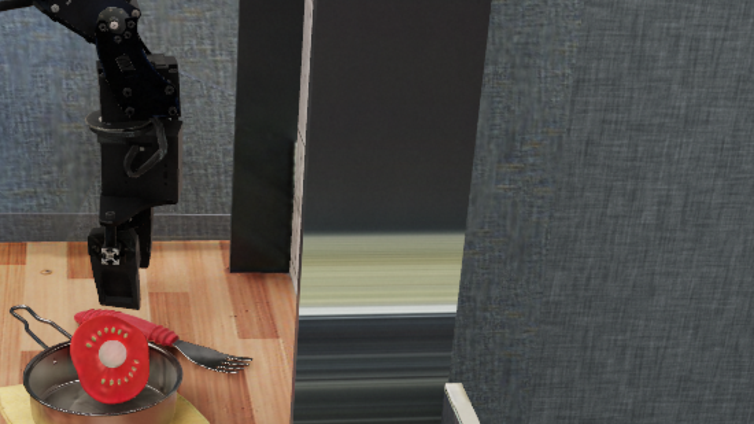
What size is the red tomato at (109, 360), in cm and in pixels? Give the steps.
Physical size ≈ 5.6 cm
Edge pixels: (109, 315), (109, 403)
Apparent size = 403 - 315 = 88 px
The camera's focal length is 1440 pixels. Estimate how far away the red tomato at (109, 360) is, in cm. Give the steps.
Distance = focal length × physical size / apparent size = 1440 × 5.6 / 88 = 91.6 cm
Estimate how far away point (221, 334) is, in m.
1.03
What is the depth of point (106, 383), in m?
0.92
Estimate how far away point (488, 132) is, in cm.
123.4
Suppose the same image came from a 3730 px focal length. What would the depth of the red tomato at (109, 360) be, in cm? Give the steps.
Distance = focal length × physical size / apparent size = 3730 × 5.6 / 88 = 237.4 cm
